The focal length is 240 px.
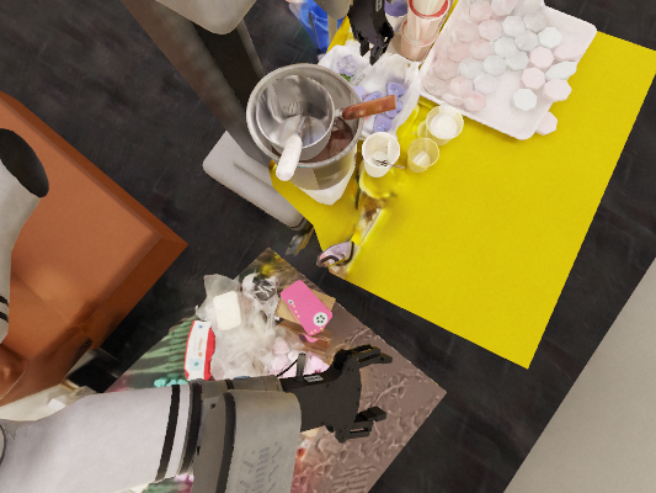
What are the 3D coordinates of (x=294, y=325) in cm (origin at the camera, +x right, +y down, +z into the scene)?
(-10.1, 26.2, 78.1)

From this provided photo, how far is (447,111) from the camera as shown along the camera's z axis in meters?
0.435

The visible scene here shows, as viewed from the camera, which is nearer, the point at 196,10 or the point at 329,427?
the point at 329,427

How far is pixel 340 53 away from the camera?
471 millimetres

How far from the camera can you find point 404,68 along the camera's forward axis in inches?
17.66

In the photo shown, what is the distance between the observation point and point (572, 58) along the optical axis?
432 mm

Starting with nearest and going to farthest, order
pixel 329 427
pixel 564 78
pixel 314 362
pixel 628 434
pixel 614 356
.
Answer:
pixel 329 427
pixel 564 78
pixel 314 362
pixel 628 434
pixel 614 356

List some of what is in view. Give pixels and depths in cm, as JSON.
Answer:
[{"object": "phone", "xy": [307, 303], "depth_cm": 68.4}, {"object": "small cup", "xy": [419, 148], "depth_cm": 44.3}, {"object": "pale pink octagonal block", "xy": [554, 86], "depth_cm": 42.3}]

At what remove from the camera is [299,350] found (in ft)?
2.348

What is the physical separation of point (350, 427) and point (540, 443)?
1631 millimetres

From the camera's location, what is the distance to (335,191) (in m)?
0.412

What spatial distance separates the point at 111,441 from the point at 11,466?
60 millimetres

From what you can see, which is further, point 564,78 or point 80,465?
point 564,78

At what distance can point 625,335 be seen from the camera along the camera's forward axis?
3.685ft

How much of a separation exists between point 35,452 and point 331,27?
114.8cm

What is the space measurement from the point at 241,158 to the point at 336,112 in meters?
0.920

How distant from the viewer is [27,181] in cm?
21.5

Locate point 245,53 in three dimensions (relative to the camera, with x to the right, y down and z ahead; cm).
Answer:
(-20.9, -50.0, 63.8)
